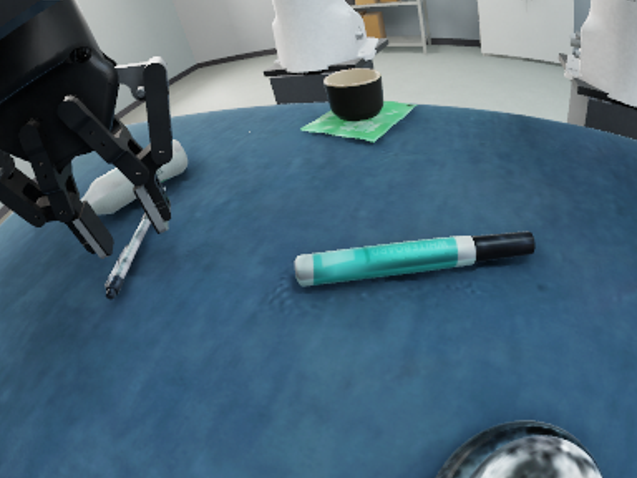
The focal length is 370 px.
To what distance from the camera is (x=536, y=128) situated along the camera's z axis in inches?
12.69

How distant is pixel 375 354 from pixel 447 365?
36 millimetres

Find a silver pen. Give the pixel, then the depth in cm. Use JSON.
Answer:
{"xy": [111, 281], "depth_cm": 23.6}

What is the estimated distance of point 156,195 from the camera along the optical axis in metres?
0.21

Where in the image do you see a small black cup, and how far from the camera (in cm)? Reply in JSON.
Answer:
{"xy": [359, 100], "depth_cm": 34.1}

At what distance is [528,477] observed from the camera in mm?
88

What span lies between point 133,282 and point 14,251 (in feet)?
0.83

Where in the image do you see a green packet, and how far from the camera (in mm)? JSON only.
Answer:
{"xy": [337, 128], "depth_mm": 362}

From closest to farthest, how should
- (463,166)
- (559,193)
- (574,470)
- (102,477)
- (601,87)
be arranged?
(574,470) < (102,477) < (559,193) < (463,166) < (601,87)

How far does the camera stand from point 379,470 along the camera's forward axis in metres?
0.13

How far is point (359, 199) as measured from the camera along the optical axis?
0.27 m

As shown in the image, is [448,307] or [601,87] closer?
[448,307]

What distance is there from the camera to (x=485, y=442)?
12.1cm

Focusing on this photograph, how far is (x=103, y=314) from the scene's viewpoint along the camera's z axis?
22.6 cm

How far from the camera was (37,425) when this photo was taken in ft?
0.52

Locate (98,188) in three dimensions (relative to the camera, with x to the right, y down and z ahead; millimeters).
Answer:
(-209, -55, 308)

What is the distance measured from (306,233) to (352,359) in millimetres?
104

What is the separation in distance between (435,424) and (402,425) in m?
0.01

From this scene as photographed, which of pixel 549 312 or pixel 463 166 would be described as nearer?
pixel 549 312

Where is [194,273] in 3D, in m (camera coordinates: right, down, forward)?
(-0.085, 0.023, 0.241)
